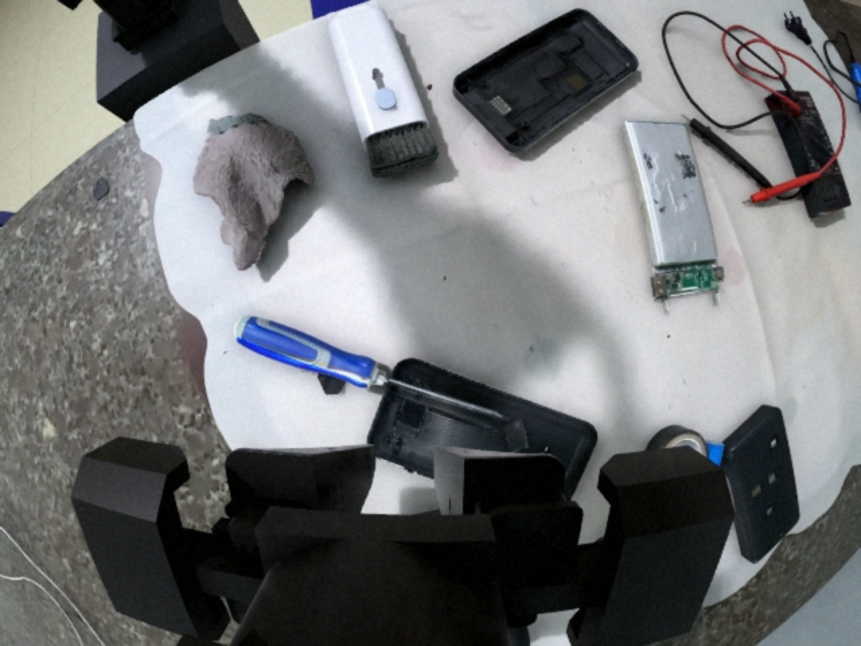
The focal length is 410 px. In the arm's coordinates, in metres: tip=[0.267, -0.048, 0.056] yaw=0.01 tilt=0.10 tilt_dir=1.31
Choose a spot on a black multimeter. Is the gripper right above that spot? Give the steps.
Black multimeter: pixel (830, 199)
Spot straight below the gripper: (408, 417)
Gap right in the picture ≈ 0.393 m
Gap up in the picture ≈ 0.176 m
Picture right, in the arm's axes = (cos(yaw), sin(yaw)) = (cos(0.01), sin(0.01)) = (1.000, 0.010)
Picture up, in the arm's axes = (-sin(yaw), cos(yaw)) = (-0.010, 1.000)
Move = gap right × picture right + gap up × picture up = 0.393 × (1.000, 0.010) + 0.176 × (-0.010, 1.000) = (0.391, 0.180) m
Goal = tip + move = (0.267, -0.048) + (0.391, 0.180) = (0.658, 0.132) m
Distance to move = √(0.391² + 0.180²) = 0.430 m
Lined up (within 0.02 m)? 0.430 ≥ 0.02, so no
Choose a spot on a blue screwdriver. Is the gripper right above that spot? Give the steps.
Blue screwdriver: pixel (311, 350)
Spot straight below the gripper: (408, 417)
Gap right in the picture ≈ -0.057 m
Gap up in the picture ≈ 0.043 m
Picture right, in the arm's axes = (cos(yaw), sin(yaw)) = (cos(0.01), sin(0.01)) = (1.000, 0.010)
Picture up, in the arm's axes = (-sin(yaw), cos(yaw)) = (-0.010, 1.000)
Move = gap right × picture right + gap up × picture up = -0.057 × (1.000, 0.010) + 0.043 × (-0.010, 1.000) = (-0.057, 0.042) m
Goal = tip + move = (0.267, -0.048) + (-0.057, 0.042) = (0.210, -0.006) m
Distance to move = √((-0.057)² + 0.042²) = 0.071 m
Lined up (within 0.02 m)? 0.071 ≥ 0.02, so no
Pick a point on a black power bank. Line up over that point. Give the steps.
Black power bank: pixel (766, 444)
Spot straight below the gripper: (408, 417)
Gap right in the picture ≈ 0.281 m
Gap up in the picture ≈ -0.038 m
Picture right, in the arm's axes = (cos(yaw), sin(yaw)) = (cos(0.01), sin(0.01)) = (1.000, 0.010)
Picture up, in the arm's axes = (-sin(yaw), cos(yaw)) = (-0.010, 1.000)
Move = gap right × picture right + gap up × picture up = 0.281 × (1.000, 0.010) + (-0.038) × (-0.010, 1.000) = (0.281, -0.035) m
Goal = tip + move = (0.267, -0.048) + (0.281, -0.035) = (0.548, -0.083) m
Distance to move = √(0.281² + (-0.035)²) = 0.283 m
Already lined up (within 0.02 m)? 0.283 ≥ 0.02, so no
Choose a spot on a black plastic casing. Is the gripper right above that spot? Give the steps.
Black plastic casing: pixel (558, 55)
Spot straight below the gripper: (408, 417)
Gap right in the picture ≈ 0.111 m
Gap up in the picture ≈ 0.261 m
Picture right, in the arm's axes = (cos(yaw), sin(yaw)) = (cos(0.01), sin(0.01)) = (1.000, 0.010)
Picture up, in the arm's axes = (-sin(yaw), cos(yaw)) = (-0.010, 1.000)
Move = gap right × picture right + gap up × picture up = 0.111 × (1.000, 0.010) + 0.261 × (-0.010, 1.000) = (0.108, 0.262) m
Goal = tip + move = (0.267, -0.048) + (0.108, 0.262) = (0.375, 0.214) m
Distance to move = √(0.108² + 0.262²) = 0.283 m
Lined up (within 0.02 m)? 0.283 ≥ 0.02, so no
